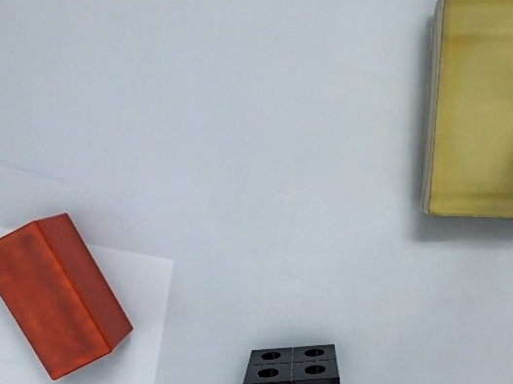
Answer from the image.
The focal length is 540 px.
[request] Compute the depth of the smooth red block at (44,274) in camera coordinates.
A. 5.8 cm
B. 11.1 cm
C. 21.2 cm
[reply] C.
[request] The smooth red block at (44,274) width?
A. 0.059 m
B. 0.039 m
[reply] B.
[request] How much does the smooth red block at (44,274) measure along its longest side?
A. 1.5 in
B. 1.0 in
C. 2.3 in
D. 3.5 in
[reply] C.
